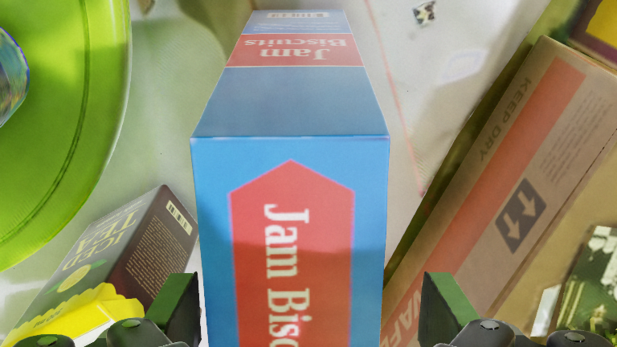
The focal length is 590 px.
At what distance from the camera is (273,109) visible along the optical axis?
0.166 metres

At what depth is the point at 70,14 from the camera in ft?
0.866

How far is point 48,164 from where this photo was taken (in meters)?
0.294

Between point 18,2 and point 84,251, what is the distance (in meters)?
0.140

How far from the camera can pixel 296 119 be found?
158mm

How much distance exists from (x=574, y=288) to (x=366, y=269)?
155 mm

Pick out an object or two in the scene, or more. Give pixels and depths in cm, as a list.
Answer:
- small paper scrap (427, 14): 32.8 cm
- blue box (280, 150): 14.8 cm

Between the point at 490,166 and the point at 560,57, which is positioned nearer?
the point at 560,57

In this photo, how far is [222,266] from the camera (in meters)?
0.162

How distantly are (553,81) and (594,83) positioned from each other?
0.124 feet

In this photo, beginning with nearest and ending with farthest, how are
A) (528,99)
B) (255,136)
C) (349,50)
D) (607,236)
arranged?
(255,136) → (349,50) → (607,236) → (528,99)

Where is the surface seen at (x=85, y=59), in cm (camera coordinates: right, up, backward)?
(-10.3, 5.3, -27.2)

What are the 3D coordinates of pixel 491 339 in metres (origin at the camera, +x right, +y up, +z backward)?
(0.042, -0.038, -0.136)

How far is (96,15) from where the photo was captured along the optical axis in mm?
264

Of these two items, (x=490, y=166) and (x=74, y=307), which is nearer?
(x=74, y=307)

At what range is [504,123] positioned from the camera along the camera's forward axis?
35.0 centimetres

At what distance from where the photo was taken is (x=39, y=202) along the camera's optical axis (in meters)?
0.302

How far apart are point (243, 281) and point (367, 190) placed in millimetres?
44
